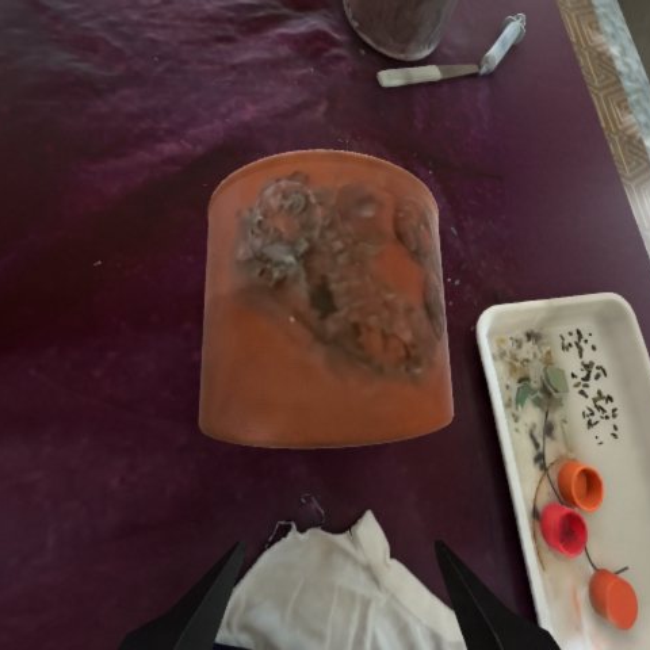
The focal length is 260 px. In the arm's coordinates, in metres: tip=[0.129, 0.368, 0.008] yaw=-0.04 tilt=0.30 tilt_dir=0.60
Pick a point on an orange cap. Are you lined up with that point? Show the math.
Orange cap: pixel (623, 603)
Spot straight below the gripper: (310, 459)
Gap right in the picture ≈ 0.239 m
Gap up in the picture ≈ -0.113 m
Picture right, in the arm's axes = (cos(yaw), sin(yaw)) = (cos(-0.04), sin(-0.04)) = (0.999, -0.040)
Picture up, in the arm's axes = (-sin(yaw), cos(yaw)) = (0.040, 0.999)
Move = gap right * picture right + gap up * picture up = 0.239 * (0.999, -0.040) + (-0.113) * (0.040, 0.999) = (0.234, -0.122) m
Target = tip + move = (0.129, 0.368) + (0.234, -0.122) = (0.363, 0.246) m
Distance to move = sqrt(0.234^2 + (-0.122)^2) = 0.264 m
Lined up (within 0.02 m)? 0.264 >= 0.02, so no
